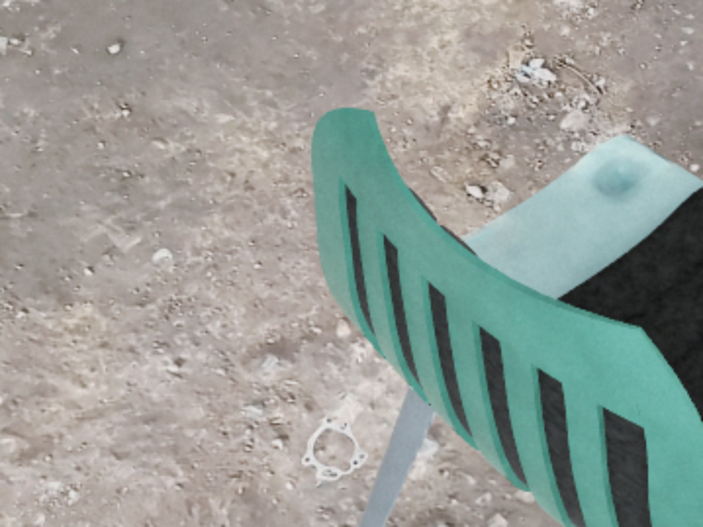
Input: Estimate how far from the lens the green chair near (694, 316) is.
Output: 2.37 metres
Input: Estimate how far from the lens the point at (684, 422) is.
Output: 1.94 metres
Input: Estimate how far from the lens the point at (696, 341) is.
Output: 2.36 metres
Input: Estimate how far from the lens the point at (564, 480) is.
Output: 2.13 metres
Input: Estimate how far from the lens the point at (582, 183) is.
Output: 2.47 metres
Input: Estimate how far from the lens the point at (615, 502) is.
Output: 2.09 metres
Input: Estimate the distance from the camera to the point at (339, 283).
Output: 2.27 metres
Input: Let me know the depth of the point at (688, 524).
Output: 2.03 metres
